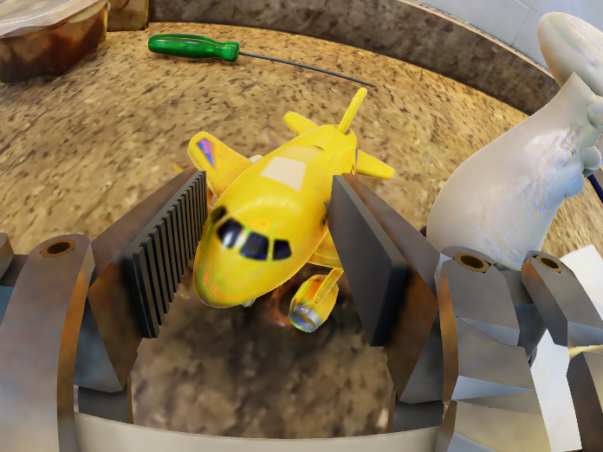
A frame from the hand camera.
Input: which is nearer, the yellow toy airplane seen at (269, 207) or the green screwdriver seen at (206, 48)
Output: yellow toy airplane
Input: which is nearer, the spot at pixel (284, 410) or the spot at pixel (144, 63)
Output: spot at pixel (284, 410)
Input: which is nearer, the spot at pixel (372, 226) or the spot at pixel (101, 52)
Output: spot at pixel (372, 226)
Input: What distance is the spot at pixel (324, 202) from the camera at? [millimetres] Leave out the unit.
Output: 117
